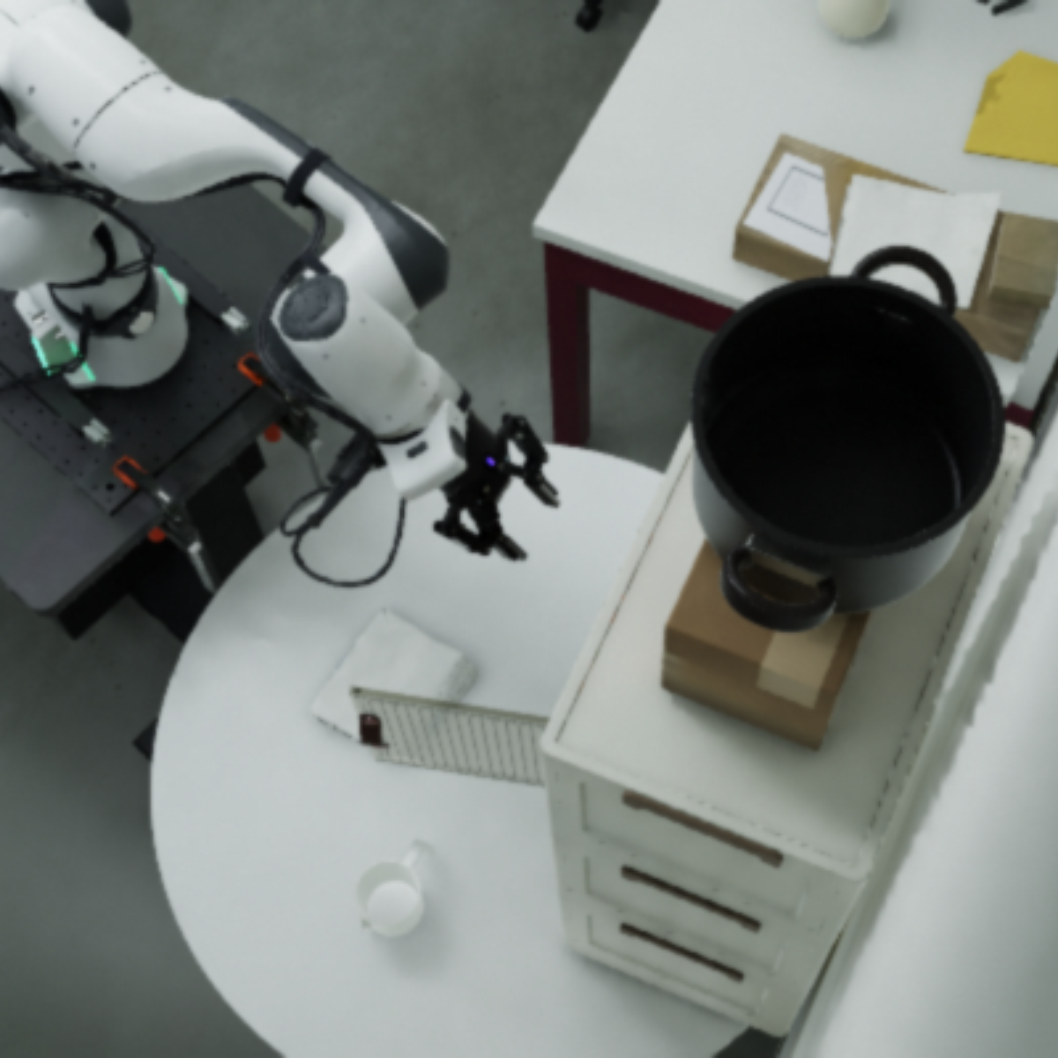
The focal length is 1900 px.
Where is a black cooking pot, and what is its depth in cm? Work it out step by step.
Location: (863, 482)
Opposite edges: (791, 283), (897, 599)
Size in the image = √((897 - 791)² + (599 - 283)²) = 333 px
Actual size ≈ 26.3 cm
Depth = focal length × actual size / size in the image = 1900 × 26.3 / 333 = 150.1 cm
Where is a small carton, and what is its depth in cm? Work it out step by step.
Location: (1019, 234)
Opposite edges: (994, 255), (1057, 265)
Size in the image = √((1057 - 994)² + (265 - 255)²) = 64 px
Actual size ≈ 8.9 cm
Depth = focal length × actual size / size in the image = 1900 × 8.9 / 64 = 264.2 cm
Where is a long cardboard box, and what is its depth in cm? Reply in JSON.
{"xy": [752, 244], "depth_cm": 272.6}
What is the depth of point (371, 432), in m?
1.692
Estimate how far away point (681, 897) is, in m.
1.872
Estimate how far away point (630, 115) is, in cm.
287.4
